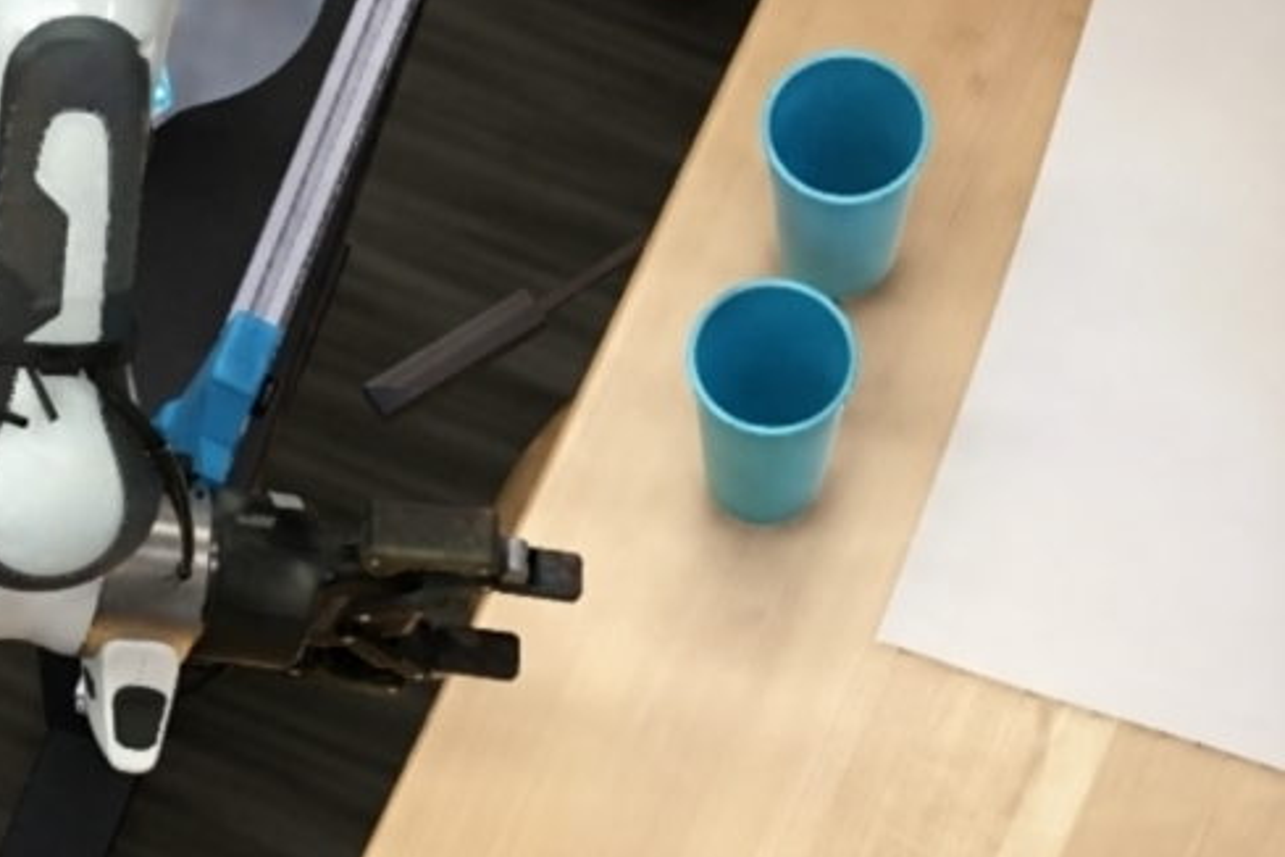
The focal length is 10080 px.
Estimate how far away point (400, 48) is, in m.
4.928
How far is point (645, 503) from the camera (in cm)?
465.3
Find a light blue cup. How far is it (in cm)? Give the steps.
Pixel: (750, 371)
Endpoints: (696, 402), (842, 402)
Size in pixels = 842 - 696 = 146 px
Real size ~ 6.6 cm
Distance from the camera = focal length * real size / size in pixels = 10080 * 6.6 / 146 = 455.7 cm
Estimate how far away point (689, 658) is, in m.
4.623
